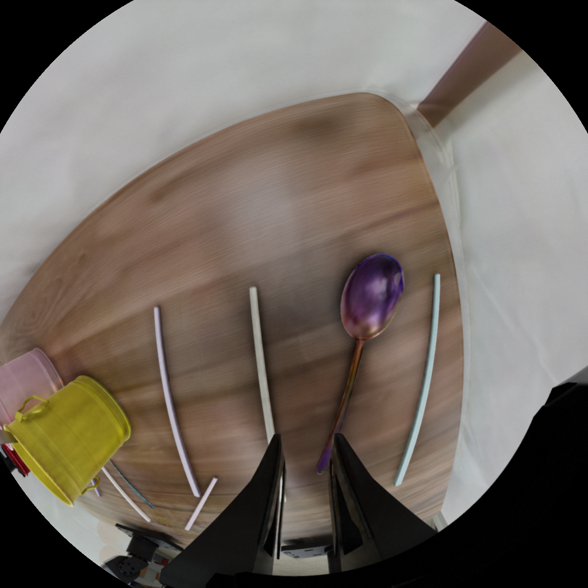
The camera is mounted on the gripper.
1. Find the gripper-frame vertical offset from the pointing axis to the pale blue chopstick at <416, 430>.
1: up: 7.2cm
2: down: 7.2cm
2: down: 7.2cm
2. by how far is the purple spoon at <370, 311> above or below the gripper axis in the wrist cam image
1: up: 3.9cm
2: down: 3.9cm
1: up: 3.9cm
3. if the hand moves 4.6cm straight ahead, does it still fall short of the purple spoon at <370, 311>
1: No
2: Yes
2: Yes
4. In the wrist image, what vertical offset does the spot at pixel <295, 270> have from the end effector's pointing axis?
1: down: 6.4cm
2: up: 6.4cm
2: up: 6.4cm
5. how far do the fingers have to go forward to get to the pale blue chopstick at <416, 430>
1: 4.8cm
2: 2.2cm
1: 4.8cm
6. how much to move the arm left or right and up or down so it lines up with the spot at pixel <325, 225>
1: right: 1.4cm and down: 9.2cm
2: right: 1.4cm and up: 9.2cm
2: right: 1.4cm and up: 9.2cm
